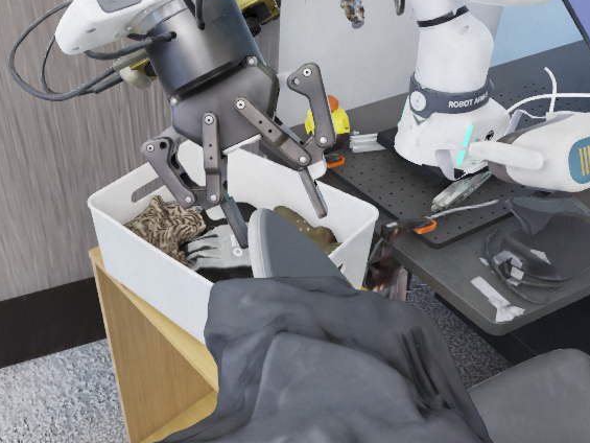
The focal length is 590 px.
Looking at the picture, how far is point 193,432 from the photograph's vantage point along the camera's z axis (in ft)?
0.975

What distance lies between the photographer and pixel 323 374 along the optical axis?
27.7cm

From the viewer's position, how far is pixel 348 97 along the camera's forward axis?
1.907 meters

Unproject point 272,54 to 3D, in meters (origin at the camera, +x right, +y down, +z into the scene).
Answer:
(-0.059, -0.402, 1.420)

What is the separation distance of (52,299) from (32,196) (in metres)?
0.349

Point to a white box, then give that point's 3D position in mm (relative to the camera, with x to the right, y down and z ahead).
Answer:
(116, 207), at (-313, -23, 1001)

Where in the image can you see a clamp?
(394,286)

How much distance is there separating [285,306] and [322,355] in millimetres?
39

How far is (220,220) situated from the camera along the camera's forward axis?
1.085 metres

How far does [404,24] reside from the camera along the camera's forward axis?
6.095ft

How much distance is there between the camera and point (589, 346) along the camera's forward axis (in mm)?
1675

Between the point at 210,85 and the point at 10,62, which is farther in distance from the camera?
the point at 10,62

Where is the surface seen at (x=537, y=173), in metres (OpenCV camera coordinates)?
(0.323, -0.071, 0.915)

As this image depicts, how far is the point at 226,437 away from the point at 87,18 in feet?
0.810

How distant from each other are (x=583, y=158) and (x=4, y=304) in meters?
1.326

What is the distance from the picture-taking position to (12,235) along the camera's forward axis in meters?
1.370

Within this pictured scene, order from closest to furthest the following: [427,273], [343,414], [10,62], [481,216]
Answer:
[343,414]
[10,62]
[427,273]
[481,216]

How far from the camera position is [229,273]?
0.991 m
